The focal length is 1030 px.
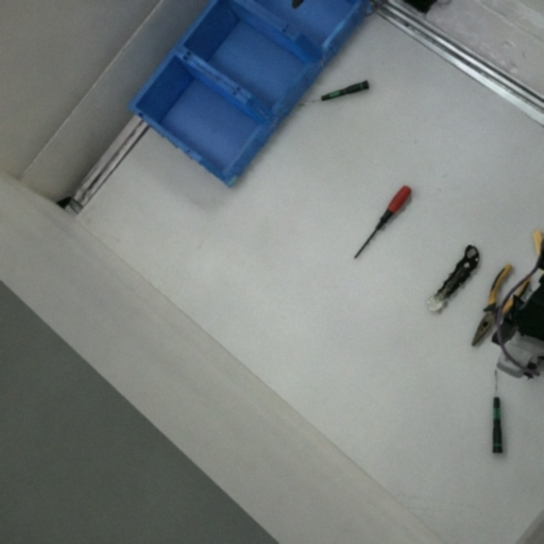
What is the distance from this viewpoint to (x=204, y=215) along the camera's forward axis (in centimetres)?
207.5

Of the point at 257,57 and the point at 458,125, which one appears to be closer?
the point at 458,125

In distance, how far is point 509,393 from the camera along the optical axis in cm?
182.0

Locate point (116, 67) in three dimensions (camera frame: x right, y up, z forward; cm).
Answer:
(-31.1, 40.9, 206.5)

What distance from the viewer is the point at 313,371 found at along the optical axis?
193.4cm

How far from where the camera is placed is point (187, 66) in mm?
2072

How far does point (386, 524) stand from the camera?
1498mm

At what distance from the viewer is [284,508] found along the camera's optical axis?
1097mm

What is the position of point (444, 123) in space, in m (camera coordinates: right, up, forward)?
(0.329, 0.283, 1.970)

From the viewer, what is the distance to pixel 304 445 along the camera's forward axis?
1611 mm

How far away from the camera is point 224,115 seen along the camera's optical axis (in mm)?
2110

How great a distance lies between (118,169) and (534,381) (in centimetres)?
94.7

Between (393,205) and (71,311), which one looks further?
(393,205)

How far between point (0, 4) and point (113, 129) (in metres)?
0.476

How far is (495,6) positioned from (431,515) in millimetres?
966

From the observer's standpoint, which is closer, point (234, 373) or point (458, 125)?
point (234, 373)

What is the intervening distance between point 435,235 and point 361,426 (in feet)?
1.246

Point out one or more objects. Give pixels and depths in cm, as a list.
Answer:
- pliers (489, 316): 184.9 cm
- utility knife (465, 262): 188.8 cm
- blue storage bin (227, 128): 210.1 cm
